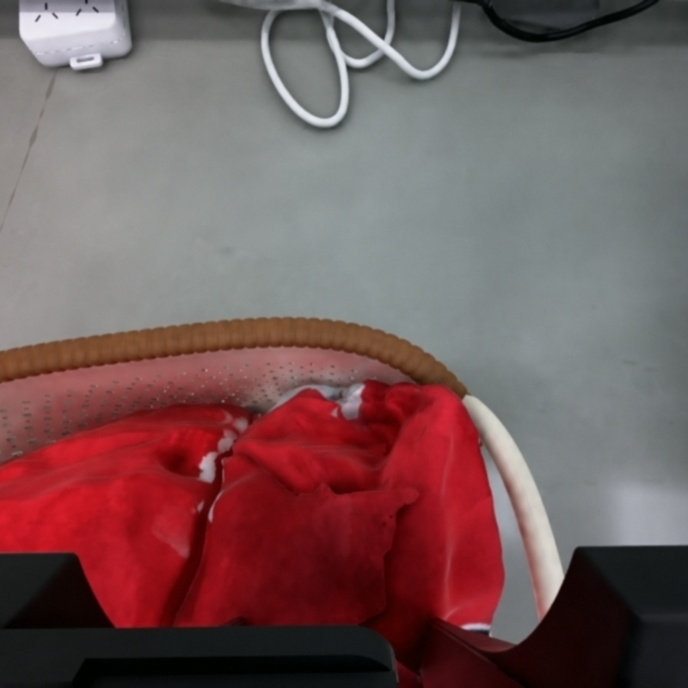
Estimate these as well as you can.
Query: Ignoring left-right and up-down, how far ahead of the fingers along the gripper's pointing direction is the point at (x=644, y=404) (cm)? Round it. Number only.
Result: 18
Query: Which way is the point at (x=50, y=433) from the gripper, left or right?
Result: left
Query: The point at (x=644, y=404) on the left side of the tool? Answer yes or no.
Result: No
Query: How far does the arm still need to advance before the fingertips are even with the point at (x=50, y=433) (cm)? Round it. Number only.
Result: 12
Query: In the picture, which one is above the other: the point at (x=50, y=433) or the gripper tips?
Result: The point at (x=50, y=433)
